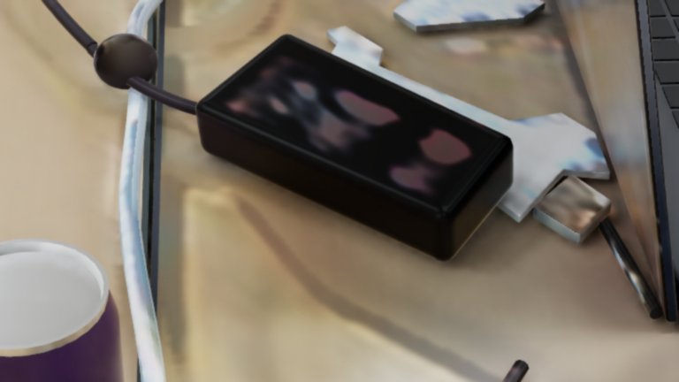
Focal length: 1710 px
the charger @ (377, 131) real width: 6.4 centimetres
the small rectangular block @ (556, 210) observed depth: 71.2 centimetres
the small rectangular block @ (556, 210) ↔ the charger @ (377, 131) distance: 8.2 centimetres
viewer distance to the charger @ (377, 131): 71.4 centimetres
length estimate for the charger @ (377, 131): 13.3 centimetres
